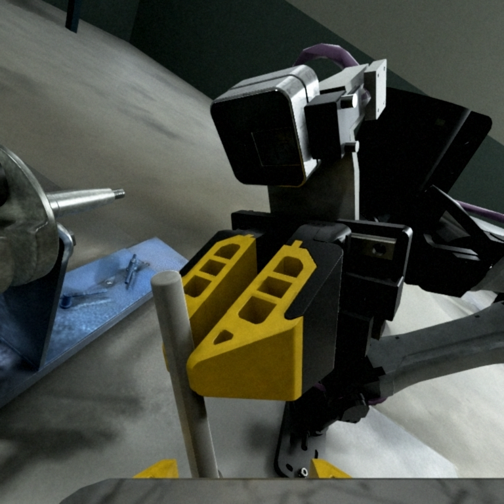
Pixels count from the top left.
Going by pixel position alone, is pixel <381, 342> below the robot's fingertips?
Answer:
no
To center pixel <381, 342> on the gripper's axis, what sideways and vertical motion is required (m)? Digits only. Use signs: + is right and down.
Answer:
(0.172, 0.115)
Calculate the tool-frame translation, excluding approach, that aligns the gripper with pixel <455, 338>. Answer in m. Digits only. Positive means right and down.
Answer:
(0.249, 0.095)
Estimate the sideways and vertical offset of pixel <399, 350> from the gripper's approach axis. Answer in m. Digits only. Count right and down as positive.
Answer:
(0.187, 0.114)
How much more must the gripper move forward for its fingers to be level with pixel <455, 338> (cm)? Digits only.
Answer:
19.8
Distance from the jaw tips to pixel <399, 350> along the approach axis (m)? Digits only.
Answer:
0.200
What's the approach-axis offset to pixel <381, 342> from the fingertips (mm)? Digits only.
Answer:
216
